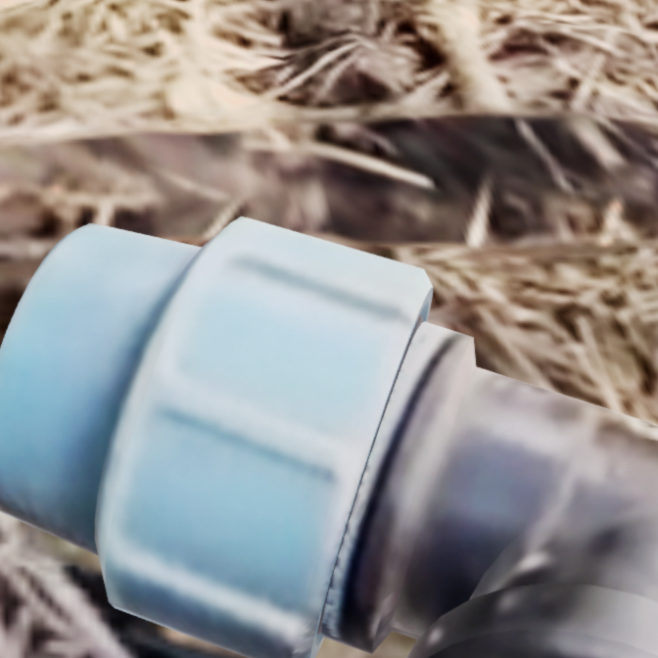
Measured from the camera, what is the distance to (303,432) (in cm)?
16.8

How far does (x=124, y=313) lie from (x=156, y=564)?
1.26 inches

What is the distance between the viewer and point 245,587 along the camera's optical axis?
6.81 inches

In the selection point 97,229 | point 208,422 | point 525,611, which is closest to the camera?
point 525,611

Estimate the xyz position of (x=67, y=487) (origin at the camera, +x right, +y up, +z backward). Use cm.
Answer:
(-3.4, -2.0, -18.1)

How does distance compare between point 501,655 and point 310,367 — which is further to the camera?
point 310,367

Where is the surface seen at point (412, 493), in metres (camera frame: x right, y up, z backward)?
(0.010, -0.020, -0.172)

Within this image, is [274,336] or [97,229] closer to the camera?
[274,336]

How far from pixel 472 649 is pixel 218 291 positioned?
2.17 inches

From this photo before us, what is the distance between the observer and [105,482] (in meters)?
0.177

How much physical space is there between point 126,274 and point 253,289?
19 millimetres

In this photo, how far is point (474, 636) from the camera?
14.9 cm

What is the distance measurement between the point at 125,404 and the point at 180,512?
1.5 cm

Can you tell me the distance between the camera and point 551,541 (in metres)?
0.166

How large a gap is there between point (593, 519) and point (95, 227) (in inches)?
3.11

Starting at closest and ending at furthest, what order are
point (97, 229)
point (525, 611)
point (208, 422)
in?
point (525, 611) < point (208, 422) < point (97, 229)

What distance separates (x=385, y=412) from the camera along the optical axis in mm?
176

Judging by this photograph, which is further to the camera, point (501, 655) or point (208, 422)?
point (208, 422)

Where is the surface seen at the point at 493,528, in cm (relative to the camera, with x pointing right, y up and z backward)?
(2.1, -2.5, -17.4)

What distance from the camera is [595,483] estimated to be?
0.571 feet

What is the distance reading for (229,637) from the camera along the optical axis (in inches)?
7.16

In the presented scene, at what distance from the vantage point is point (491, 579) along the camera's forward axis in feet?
0.557
